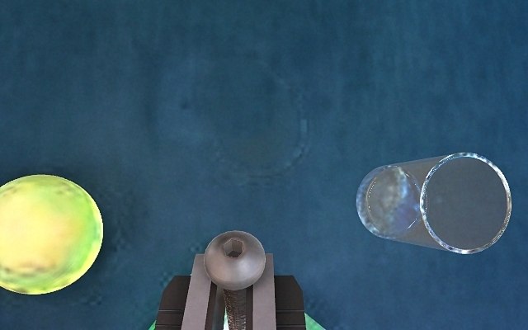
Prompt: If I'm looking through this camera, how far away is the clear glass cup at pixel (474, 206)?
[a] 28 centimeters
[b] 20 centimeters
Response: [a] 28 centimeters

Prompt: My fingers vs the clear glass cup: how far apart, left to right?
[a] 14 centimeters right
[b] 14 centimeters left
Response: [a] 14 centimeters right

